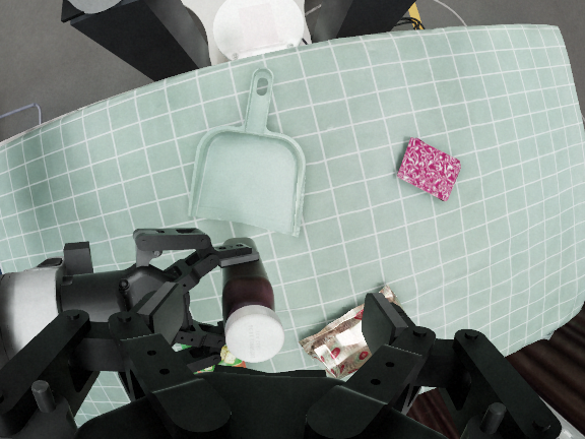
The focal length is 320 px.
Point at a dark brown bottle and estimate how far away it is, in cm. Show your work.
Location: (254, 278)
Endpoints: (221, 297), (270, 282)
Apparent size = sqrt((270 - 221)**2 + (297 - 282)**2) = 51 px
True size ~ 3.9 cm
Depth = focal length * true size / apparent size = 320 * 3.9 / 51 = 24.5 cm
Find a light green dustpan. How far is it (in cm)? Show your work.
Location: (237, 191)
Endpoints: (243, 223), (265, 67)
Apparent size = sqrt((265 - 243)**2 + (223 - 67)**2) = 158 px
True size ~ 20.5 cm
Depth = focal length * true size / apparent size = 320 * 20.5 / 158 = 41.5 cm
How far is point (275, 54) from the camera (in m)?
0.410
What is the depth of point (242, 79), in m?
0.411
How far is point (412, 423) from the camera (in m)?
0.053
